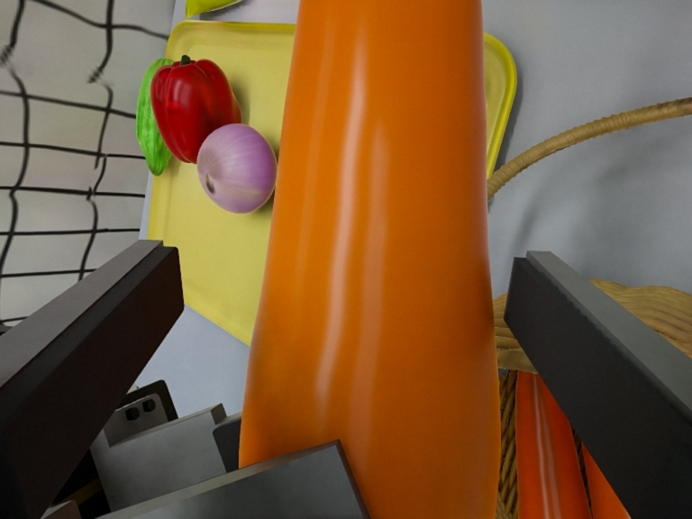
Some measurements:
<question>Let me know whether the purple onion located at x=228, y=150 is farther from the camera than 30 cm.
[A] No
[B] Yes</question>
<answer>B</answer>
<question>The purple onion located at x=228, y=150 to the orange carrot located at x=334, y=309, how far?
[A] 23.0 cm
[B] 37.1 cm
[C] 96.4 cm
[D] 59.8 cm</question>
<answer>B</answer>
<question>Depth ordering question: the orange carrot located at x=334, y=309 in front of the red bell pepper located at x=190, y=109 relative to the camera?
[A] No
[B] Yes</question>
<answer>B</answer>
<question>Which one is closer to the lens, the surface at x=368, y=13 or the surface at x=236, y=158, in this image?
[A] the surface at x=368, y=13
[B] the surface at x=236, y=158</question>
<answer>A</answer>
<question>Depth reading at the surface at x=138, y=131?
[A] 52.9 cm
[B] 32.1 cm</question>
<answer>A</answer>
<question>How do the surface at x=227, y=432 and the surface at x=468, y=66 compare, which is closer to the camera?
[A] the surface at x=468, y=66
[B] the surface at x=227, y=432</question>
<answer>A</answer>
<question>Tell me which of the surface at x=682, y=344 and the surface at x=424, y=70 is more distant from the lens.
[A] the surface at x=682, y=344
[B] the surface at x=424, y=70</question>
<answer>A</answer>
